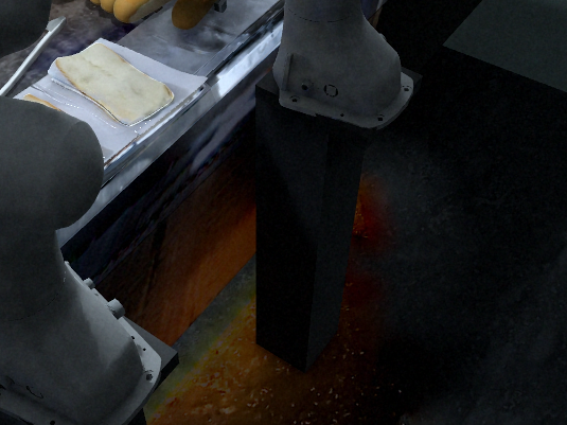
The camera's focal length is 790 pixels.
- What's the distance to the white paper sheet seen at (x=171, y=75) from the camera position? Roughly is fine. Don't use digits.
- one hundred twenty-five centimetres
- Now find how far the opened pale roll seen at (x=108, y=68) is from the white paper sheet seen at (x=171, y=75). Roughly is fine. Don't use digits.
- ten centimetres
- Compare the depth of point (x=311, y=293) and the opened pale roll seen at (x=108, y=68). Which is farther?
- point (x=311, y=293)
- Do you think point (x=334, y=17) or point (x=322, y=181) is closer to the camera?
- point (x=334, y=17)
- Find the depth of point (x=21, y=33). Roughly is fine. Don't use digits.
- sixty-six centimetres
